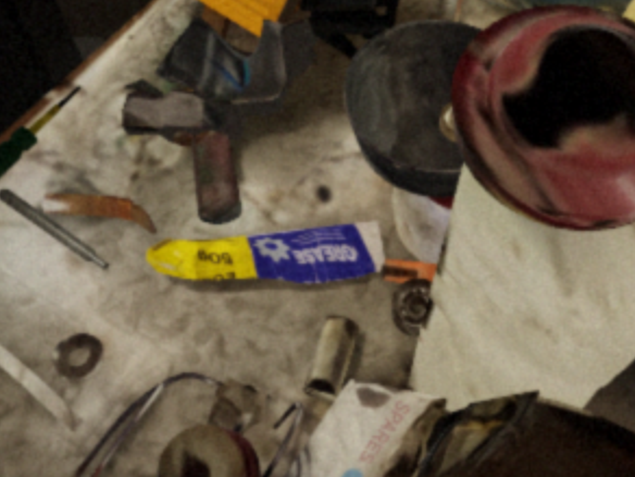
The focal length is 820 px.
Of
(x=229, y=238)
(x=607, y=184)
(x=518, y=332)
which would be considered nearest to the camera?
(x=607, y=184)

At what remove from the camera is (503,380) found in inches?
25.02

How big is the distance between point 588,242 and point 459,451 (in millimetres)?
169

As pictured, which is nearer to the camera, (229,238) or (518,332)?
(518,332)

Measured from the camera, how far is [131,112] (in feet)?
2.792

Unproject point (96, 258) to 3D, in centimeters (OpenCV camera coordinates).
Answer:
(-20.1, 1.8, 80.1)

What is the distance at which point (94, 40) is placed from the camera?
5.287ft

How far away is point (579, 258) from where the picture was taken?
0.553 meters

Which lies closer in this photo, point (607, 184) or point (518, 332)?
point (607, 184)

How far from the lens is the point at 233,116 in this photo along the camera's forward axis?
85.1cm

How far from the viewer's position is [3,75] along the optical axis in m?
1.239

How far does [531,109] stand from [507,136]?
22 millimetres

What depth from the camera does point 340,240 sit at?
0.787m

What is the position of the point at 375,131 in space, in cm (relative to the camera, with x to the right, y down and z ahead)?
(5.1, -9.1, 70.7)

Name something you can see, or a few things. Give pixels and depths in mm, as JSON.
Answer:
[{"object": "maroon rounded disc", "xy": [570, 109], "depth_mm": 463}]

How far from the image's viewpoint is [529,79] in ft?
1.570

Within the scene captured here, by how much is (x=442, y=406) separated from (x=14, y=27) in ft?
2.677

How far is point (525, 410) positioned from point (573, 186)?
0.161m
